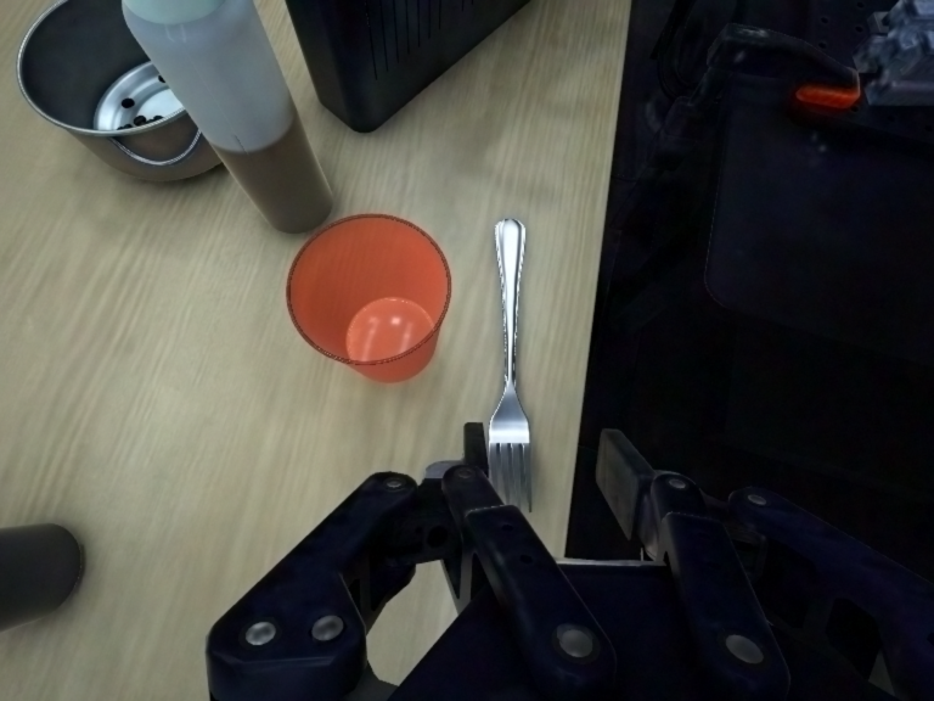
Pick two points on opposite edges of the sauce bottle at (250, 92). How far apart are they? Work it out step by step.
Real size ~ 4.8 cm
Edge pixels: (198, 128), (282, 71)
Size in pixels = sqrt((282 - 198)**2 + (128 - 71)**2) = 102 px
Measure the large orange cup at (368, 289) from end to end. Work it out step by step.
Real size ~ 7.7 cm
Edge pixels: (298, 254), (441, 326)
Size in pixels = sqrt((441 - 298)**2 + (326 - 254)**2) = 160 px
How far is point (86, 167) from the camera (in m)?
0.31
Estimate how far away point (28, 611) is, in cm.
21.2
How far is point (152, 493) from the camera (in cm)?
25.1
